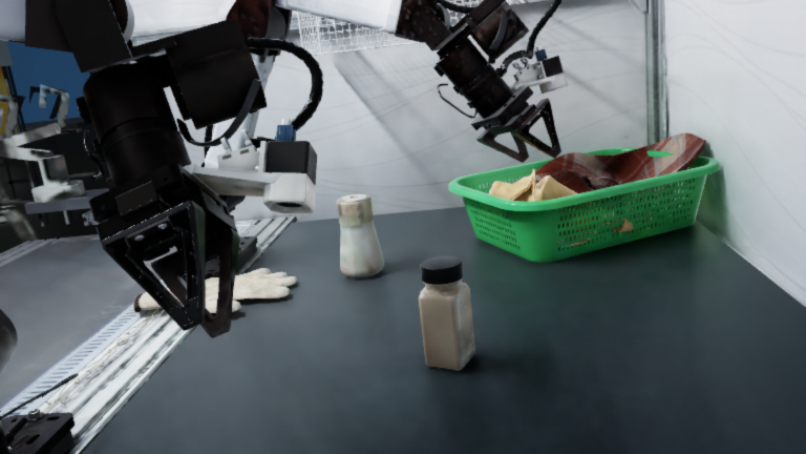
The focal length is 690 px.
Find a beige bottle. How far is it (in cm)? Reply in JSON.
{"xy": [440, 346], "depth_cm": 69.0}
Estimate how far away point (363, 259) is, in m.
0.994
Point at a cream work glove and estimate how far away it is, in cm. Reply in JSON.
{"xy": [244, 284], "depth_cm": 100.0}
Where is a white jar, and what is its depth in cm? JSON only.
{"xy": [355, 261], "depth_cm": 99.5}
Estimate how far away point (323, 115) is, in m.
1.386
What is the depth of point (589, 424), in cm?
57.6
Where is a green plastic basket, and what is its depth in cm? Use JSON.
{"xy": [530, 224], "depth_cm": 95.5}
